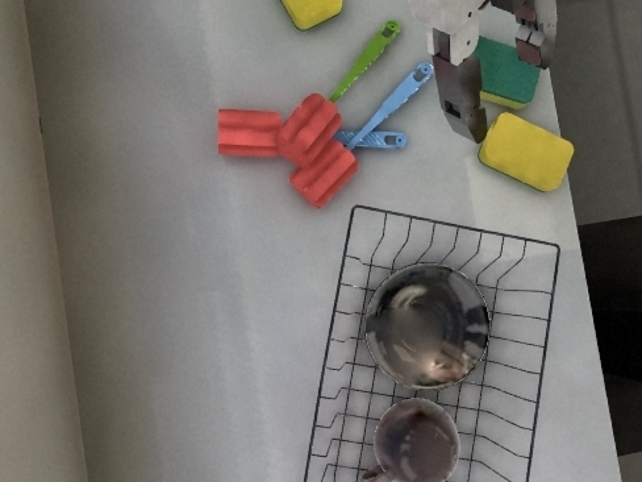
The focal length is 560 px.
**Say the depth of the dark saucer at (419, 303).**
About 69.4cm.

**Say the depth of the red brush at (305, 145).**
About 64.8cm.

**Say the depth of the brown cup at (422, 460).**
About 60.9cm.

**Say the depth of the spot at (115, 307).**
About 69.6cm.

